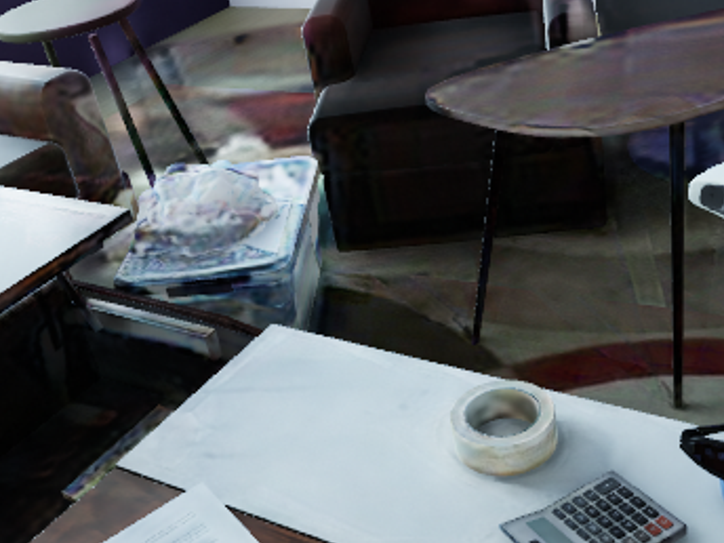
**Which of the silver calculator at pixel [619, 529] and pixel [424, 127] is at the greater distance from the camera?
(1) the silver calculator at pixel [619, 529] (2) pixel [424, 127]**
(2)

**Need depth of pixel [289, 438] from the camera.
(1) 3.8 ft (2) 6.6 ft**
(1)

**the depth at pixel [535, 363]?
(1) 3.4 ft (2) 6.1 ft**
(2)

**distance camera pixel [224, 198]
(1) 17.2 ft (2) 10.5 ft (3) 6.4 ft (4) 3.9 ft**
(3)

